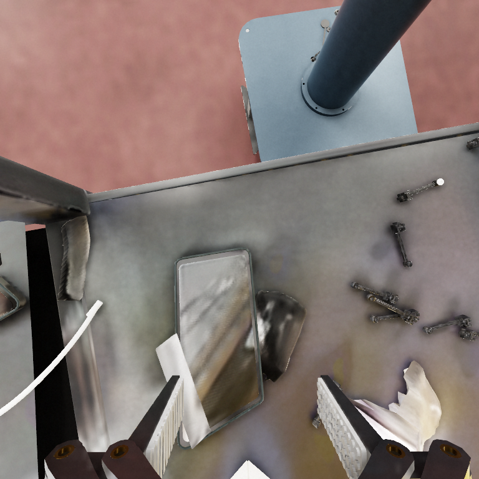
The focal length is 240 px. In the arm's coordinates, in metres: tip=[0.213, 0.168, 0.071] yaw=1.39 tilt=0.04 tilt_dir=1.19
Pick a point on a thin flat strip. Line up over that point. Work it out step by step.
Thin flat strip: pixel (191, 420)
Where the gripper would land: (243, 337)
Gap right in the picture ≈ -0.052 m
Gap up in the picture ≈ -0.080 m
Picture right, in the arm's axes = (cos(yaw), sin(yaw)) = (cos(1.39), sin(1.39)) = (0.180, 0.984)
Picture up, in the arm's axes = (-sin(yaw), cos(yaw)) = (-0.984, 0.180)
Move = gap right · picture right + gap up · picture up = -0.052 · (0.180, 0.984) + (-0.080) · (-0.984, 0.180) = (0.069, -0.066) m
Goal = tip + move = (0.213, 0.168) + (0.069, -0.066) = (0.282, 0.102) m
Length of the move = √(0.069² + (-0.066)²) = 0.095 m
Lined up before moving (within 0.02 m)? 0.095 ≥ 0.02, so no
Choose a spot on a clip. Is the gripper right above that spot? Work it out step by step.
Clip: pixel (406, 315)
Where the gripper would land: (243, 337)
Gap right in the picture ≈ 0.168 m
Gap up in the picture ≈ 0.019 m
Picture right, in the arm's axes = (cos(yaw), sin(yaw)) = (cos(1.39), sin(1.39)) = (0.180, 0.984)
Picture up, in the arm's axes = (-sin(yaw), cos(yaw)) = (-0.984, 0.180)
Move = gap right · picture right + gap up · picture up = 0.168 · (0.180, 0.984) + 0.019 · (-0.984, 0.180) = (0.012, 0.169) m
Goal = tip + move = (0.213, 0.168) + (0.012, 0.169) = (0.225, 0.337) m
Length of the move = √(0.012² + 0.169²) = 0.169 m
Lined up (within 0.02 m)? 0.169 ≥ 0.02, so no
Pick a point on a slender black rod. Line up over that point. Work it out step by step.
Slender black rod: pixel (403, 196)
Where the gripper would land: (243, 337)
Gap right in the picture ≈ 0.174 m
Gap up in the picture ≈ 0.145 m
Picture right, in the arm's axes = (cos(yaw), sin(yaw)) = (cos(1.39), sin(1.39)) = (0.180, 0.984)
Picture up, in the arm's axes = (-sin(yaw), cos(yaw)) = (-0.984, 0.180)
Move = gap right · picture right + gap up · picture up = 0.174 · (0.180, 0.984) + 0.145 · (-0.984, 0.180) = (-0.111, 0.197) m
Goal = tip + move = (0.213, 0.168) + (-0.111, 0.197) = (0.102, 0.365) m
Length of the move = √((-0.111)² + 0.197²) = 0.226 m
Lined up before moving (within 0.02 m)? 0.226 ≥ 0.02, so no
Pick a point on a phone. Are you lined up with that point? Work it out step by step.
Phone: pixel (205, 330)
Where the gripper would land: (243, 337)
Gap right in the picture ≈ -0.038 m
Gap up in the picture ≈ 0.007 m
Picture right, in the arm's axes = (cos(yaw), sin(yaw)) = (cos(1.39), sin(1.39)) = (0.180, 0.984)
Picture up, in the arm's axes = (-sin(yaw), cos(yaw)) = (-0.984, 0.180)
Move = gap right · picture right + gap up · picture up = -0.038 · (0.180, 0.984) + 0.007 · (-0.984, 0.180) = (-0.014, -0.036) m
Goal = tip + move = (0.213, 0.168) + (-0.014, -0.036) = (0.199, 0.132) m
Length of the move = √((-0.014)² + (-0.036)²) = 0.039 m
Lined up (within 0.02 m)? 0.039 ≥ 0.02, so no
